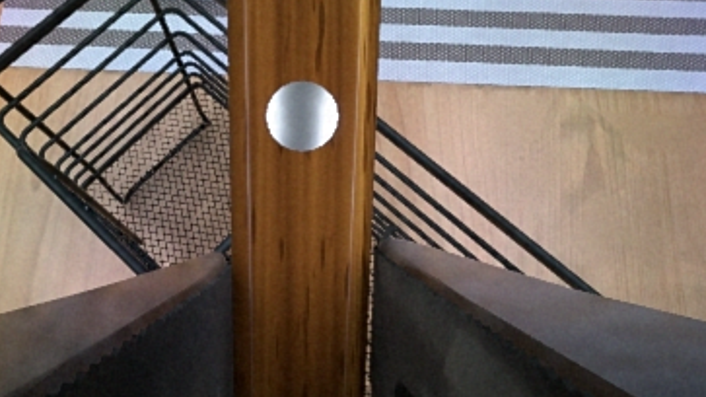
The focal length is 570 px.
When the point at <407, 78> and the black wire basket at pixel <70, 199> are compared by distance to the camera, the closer is the black wire basket at pixel <70, 199>.
Of the two, the point at <539, 117> and the utensil at pixel <321, 117>, the one nearest the camera is the utensil at pixel <321, 117>.
In this photo, of the point at <594, 6> and the point at <162, 18>, the more distant one is the point at <594, 6>.
As the crow flies, the black wire basket at pixel <70, 199> to the utensil at pixel <321, 117> is 4.2 inches.
The camera sees the point at <526, 22> at a depth of 13.2 inches.
Measured from the camera, the closer of the point at <543, 121> and the point at <294, 28> is the point at <294, 28>.
In the real scene, the point at <526, 22> and the point at <407, 78> are separated by 3.1 inches, point to point.
